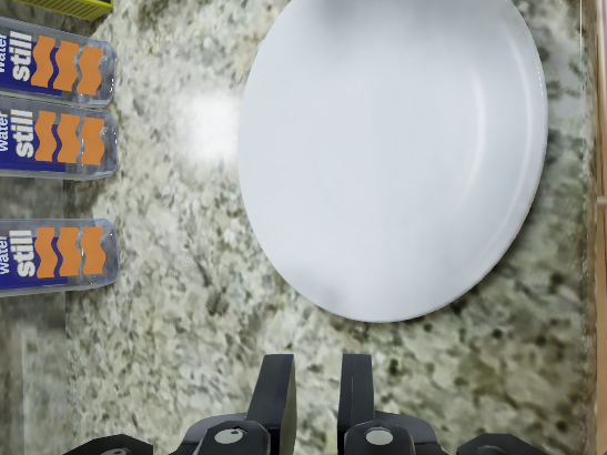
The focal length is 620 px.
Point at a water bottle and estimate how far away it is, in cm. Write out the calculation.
Position in the image: (14, 248)
Endpoints: (55, 218), (55, 291)
Size in pixels = 291 - 218 = 73 px
Actual size ≈ 6.1 cm
Depth = focal length * actual size / size in pixels = 620 * 6.1 / 73 = 51.8 cm
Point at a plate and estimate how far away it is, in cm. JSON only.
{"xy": [339, 99], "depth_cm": 40.0}
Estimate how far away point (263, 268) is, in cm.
44.9
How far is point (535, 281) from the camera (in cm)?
32.6
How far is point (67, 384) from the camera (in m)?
0.616
